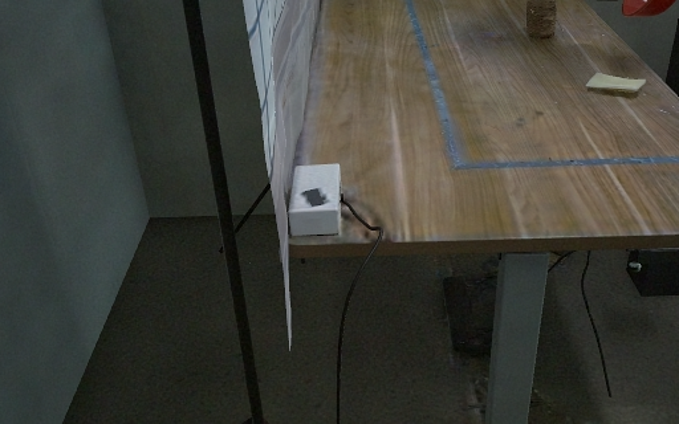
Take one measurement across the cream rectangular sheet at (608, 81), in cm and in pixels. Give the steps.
Physical span ≈ 10.2 cm
Endpoints: (590, 80), (643, 85)
Span in pixels = sqrt((643 - 590)^2 + (85 - 80)^2) = 53 px
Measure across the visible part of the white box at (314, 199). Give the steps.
Physical span ≈ 7.4 cm
Endpoints: (290, 199), (340, 199)
Span in pixels = 340 - 290 = 50 px
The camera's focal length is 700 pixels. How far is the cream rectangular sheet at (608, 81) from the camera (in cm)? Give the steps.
Distance = focal length * physical span / span in pixels = 700 * 10.2 / 53 = 134.7 cm
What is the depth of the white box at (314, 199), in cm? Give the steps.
Distance = focal length * physical span / span in pixels = 700 * 7.4 / 50 = 103.6 cm
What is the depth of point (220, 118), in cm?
252.9
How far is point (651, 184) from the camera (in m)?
1.110
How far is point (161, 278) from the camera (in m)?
2.417
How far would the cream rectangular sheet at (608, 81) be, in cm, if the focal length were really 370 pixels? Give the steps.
Distance = focal length * physical span / span in pixels = 370 * 10.2 / 53 = 71.2 cm
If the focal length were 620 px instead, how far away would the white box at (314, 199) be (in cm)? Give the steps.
Distance = focal length * physical span / span in pixels = 620 * 7.4 / 50 = 91.8 cm
